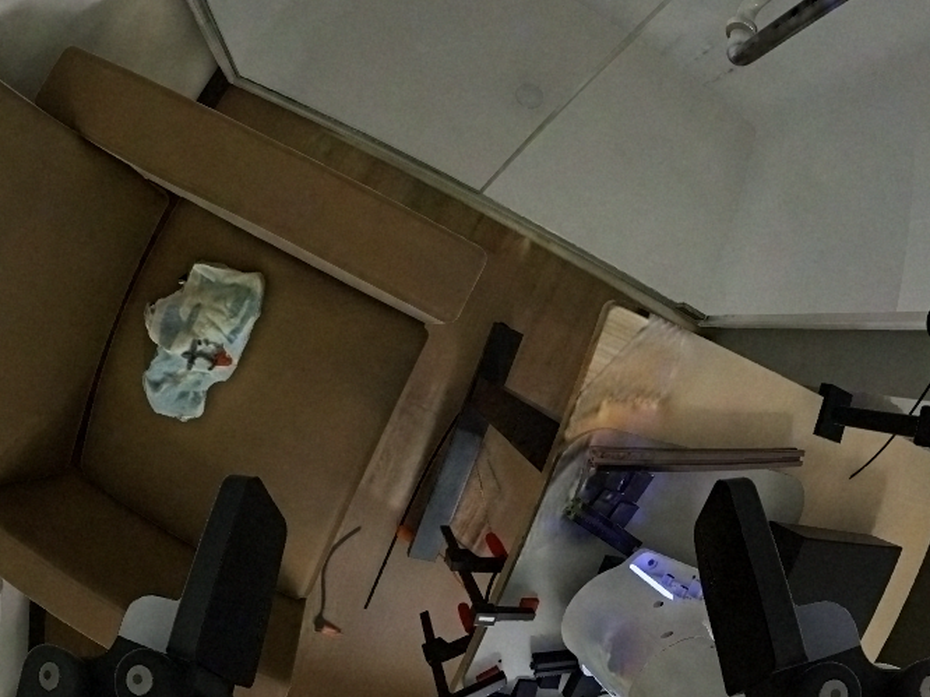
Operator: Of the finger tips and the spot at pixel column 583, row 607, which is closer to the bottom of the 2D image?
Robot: The spot at pixel column 583, row 607 is closer to the bottom edge than the finger tips.
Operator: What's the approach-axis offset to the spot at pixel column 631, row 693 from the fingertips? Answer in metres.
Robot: Something like 0.020 metres.
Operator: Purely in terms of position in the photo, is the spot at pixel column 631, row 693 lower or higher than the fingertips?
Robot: In the photo, the spot at pixel column 631, row 693 appears lower than the fingertips.
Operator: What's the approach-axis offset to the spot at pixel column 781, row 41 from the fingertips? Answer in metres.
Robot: Something like 0.364 metres.
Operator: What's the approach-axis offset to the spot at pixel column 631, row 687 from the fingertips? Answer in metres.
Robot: Something like 0.025 metres.
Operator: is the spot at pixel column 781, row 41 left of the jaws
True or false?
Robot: False
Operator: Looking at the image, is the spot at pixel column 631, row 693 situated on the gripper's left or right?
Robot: I'm going with right.
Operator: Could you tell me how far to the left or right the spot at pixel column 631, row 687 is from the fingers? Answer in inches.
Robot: Approximately 4.9 inches to the right.
